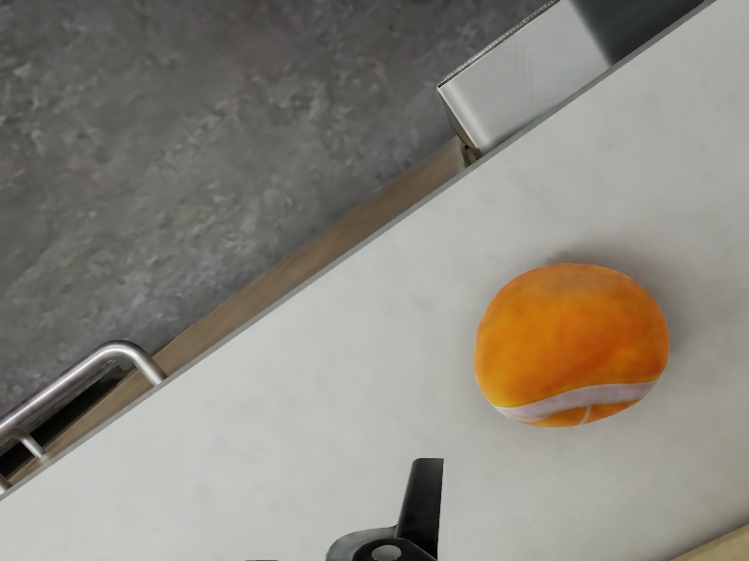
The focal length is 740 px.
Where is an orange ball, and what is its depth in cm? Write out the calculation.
Location: (563, 321)
Opposite edges: (474, 345), (668, 345)
Apparent span = 668 - 474 = 194 px
Actual span ≈ 5.1 cm
Distance from the camera = focal length × actual span / apparent span = 740 × 5.1 / 194 = 19.5 cm
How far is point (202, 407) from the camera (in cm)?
23.9
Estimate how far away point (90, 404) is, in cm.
88.6
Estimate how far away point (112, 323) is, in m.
1.119
